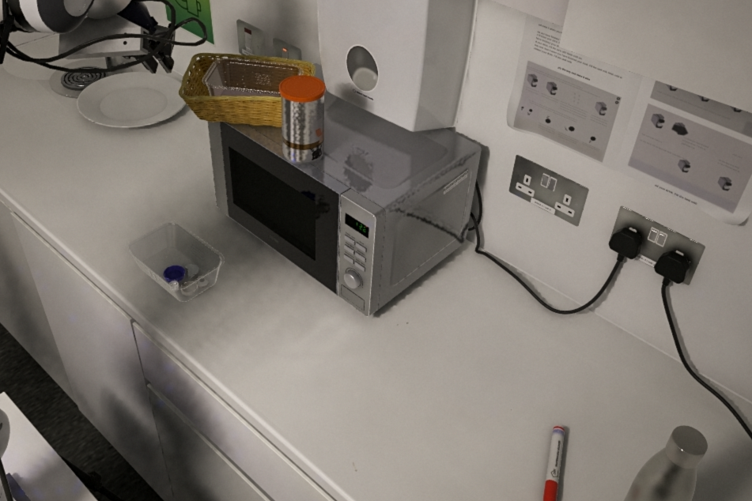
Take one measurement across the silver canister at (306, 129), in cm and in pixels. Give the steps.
Physical size ~ 7.0 cm
Edge pixels: (282, 129), (324, 129)
Size in pixels = 324 - 282 = 42 px
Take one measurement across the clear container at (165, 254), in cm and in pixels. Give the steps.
Physical size ~ 11.5 cm
Edge pixels: (155, 281), (195, 233)
Size in pixels = sqrt((195 - 155)**2 + (281 - 233)**2) = 62 px
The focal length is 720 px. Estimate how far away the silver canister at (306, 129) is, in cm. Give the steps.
Depth = focal length * physical size / size in pixels = 720 * 7.0 / 42 = 120.0 cm
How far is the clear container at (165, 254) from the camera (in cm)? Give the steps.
Depth = focal length * physical size / size in pixels = 720 * 11.5 / 62 = 133.5 cm
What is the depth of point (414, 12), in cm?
113.8
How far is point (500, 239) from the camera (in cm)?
142.1
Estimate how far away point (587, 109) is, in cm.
115.7
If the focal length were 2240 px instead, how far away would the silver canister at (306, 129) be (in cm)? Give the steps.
Depth = focal length * physical size / size in pixels = 2240 * 7.0 / 42 = 373.3 cm
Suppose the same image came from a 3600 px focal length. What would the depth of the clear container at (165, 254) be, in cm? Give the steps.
Depth = focal length * physical size / size in pixels = 3600 * 11.5 / 62 = 667.7 cm
